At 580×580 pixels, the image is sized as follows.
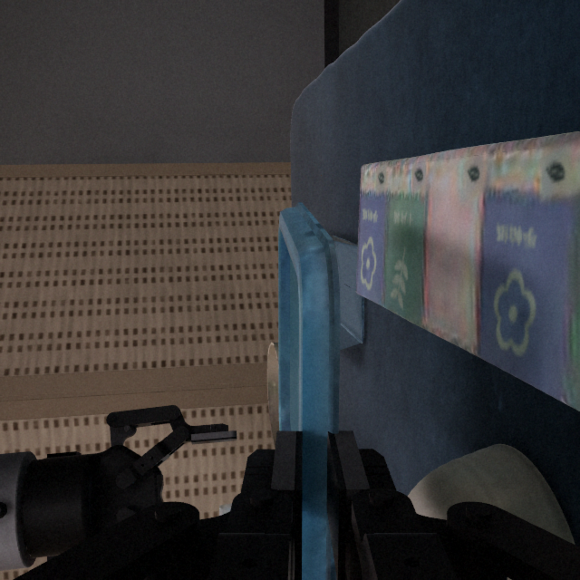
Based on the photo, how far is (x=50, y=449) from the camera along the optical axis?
1024mm

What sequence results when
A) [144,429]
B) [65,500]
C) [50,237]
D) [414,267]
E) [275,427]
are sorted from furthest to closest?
[50,237]
[144,429]
[275,427]
[65,500]
[414,267]

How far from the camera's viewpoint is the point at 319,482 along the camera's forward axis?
0.181 m

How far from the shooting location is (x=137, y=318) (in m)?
1.110

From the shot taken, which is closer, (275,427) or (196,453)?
(275,427)

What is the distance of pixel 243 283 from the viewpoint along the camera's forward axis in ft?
3.858

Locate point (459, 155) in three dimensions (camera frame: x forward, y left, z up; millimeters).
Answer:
(253, -63, 50)

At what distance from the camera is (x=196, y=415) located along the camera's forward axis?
1.052 m

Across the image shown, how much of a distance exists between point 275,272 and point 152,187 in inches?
11.78

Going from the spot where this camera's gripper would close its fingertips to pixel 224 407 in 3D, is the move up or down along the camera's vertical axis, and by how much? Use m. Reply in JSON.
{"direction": "down", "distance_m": 0.133}

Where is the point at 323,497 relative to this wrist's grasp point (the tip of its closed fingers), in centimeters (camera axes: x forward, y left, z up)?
(0.6, -0.2, -0.7)

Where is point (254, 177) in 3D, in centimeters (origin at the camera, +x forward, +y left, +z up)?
(133.5, 7.0, 22.0)

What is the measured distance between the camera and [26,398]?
3.296 feet

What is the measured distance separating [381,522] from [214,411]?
0.948m

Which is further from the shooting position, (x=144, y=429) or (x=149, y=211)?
(x=149, y=211)

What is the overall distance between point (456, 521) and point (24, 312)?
1.068 metres

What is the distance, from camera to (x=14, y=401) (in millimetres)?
1003

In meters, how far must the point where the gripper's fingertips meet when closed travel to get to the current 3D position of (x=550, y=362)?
0.075

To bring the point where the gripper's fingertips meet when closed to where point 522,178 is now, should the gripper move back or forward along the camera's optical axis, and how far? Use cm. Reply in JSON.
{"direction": "forward", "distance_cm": 3.2}

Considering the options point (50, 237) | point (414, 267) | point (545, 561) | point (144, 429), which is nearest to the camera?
point (545, 561)

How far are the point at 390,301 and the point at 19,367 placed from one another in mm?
847

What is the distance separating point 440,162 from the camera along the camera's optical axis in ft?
0.889

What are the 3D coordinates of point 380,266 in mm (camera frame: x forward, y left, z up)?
(346, -46, 12)

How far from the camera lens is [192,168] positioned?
4.357ft

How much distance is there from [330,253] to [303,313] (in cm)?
1.7

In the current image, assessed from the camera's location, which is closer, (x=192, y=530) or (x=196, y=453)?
(x=192, y=530)

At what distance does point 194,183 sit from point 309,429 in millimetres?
1170
